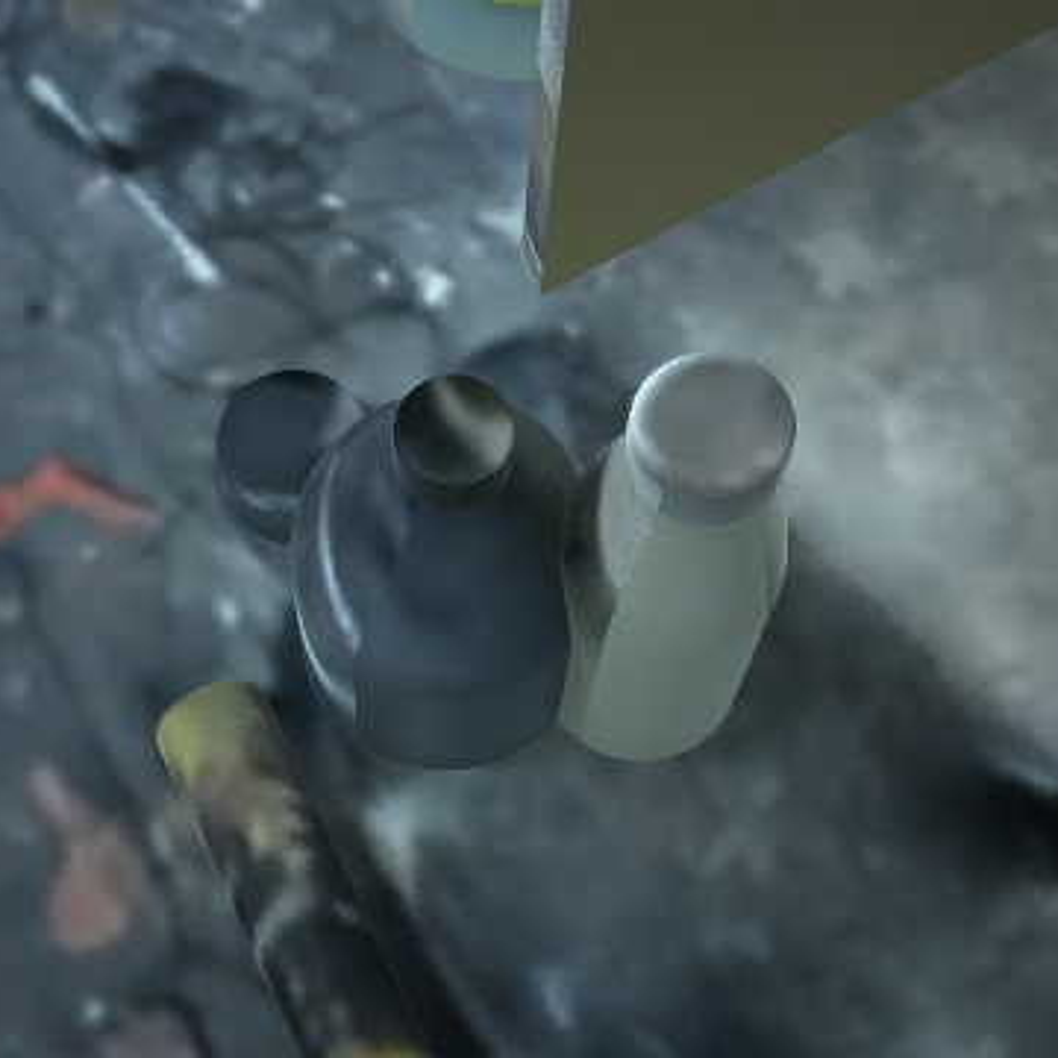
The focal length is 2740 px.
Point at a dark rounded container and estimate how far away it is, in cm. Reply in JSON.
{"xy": [398, 574], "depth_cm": 55.6}
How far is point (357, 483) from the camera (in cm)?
56.0
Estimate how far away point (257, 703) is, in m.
0.632
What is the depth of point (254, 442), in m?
0.652
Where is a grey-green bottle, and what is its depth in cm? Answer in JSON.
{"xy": [659, 671], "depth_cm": 57.2}
